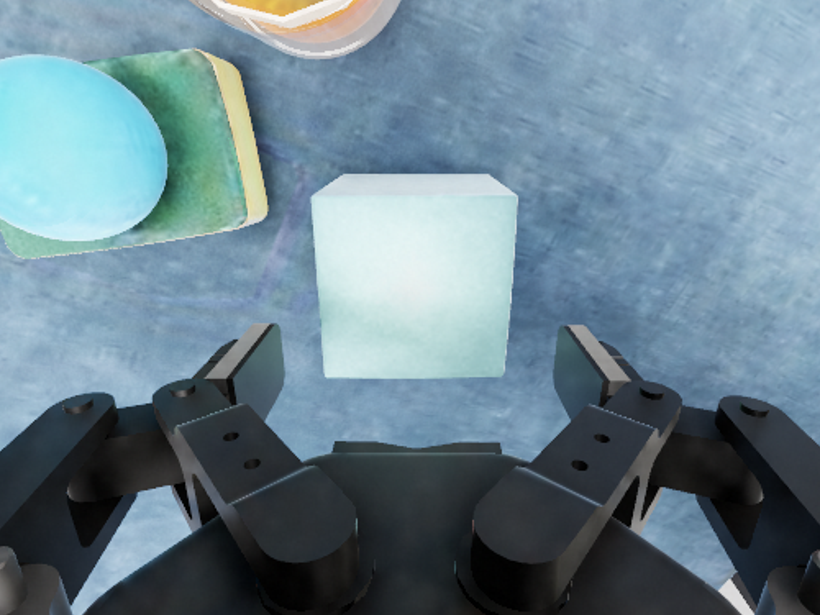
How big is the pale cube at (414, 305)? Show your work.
Actual size: about 8.7 cm
Endpoints: (414, 174), (414, 378)
Size in pixels = 378 - 174 = 204 px
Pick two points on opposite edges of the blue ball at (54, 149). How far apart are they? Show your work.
Actual size: about 5.7 cm
Endpoints: (16, 226), (95, 69)
Size in pixels = sqrt((95 - 16)^2 + (226 - 69)^2) = 176 px
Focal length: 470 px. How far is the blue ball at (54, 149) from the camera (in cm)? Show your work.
Distance from the camera = focal length * actual size / size in pixels = 470 * 5.7 / 176 = 15.2 cm
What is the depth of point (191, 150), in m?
0.19
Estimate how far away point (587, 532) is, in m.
0.06
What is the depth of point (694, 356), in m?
0.26
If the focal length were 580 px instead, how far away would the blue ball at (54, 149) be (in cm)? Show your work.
Distance from the camera = focal length * actual size / size in pixels = 580 * 5.7 / 176 = 18.8 cm
